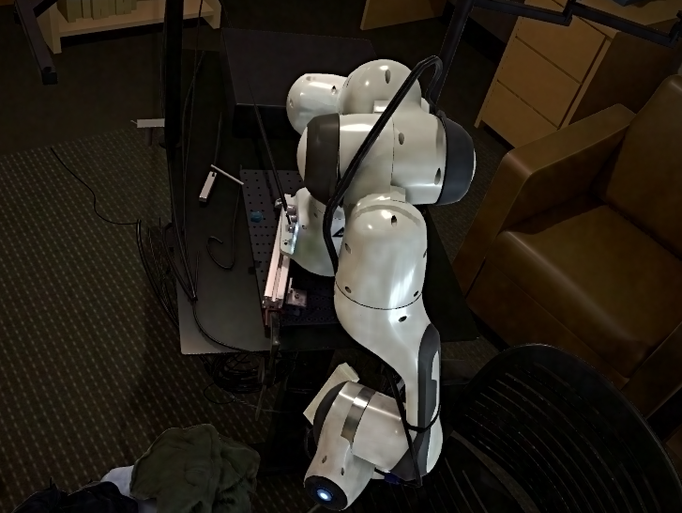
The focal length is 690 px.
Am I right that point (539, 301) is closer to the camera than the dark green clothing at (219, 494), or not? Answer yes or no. no
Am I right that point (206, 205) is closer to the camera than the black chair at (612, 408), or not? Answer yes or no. no
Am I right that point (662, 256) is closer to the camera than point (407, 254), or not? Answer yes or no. no
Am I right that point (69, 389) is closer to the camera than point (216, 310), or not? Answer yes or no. no
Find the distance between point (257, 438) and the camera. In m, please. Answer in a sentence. It's roughly 1.97 m from the lens.
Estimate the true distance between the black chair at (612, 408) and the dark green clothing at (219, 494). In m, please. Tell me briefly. Close to 0.68 m.
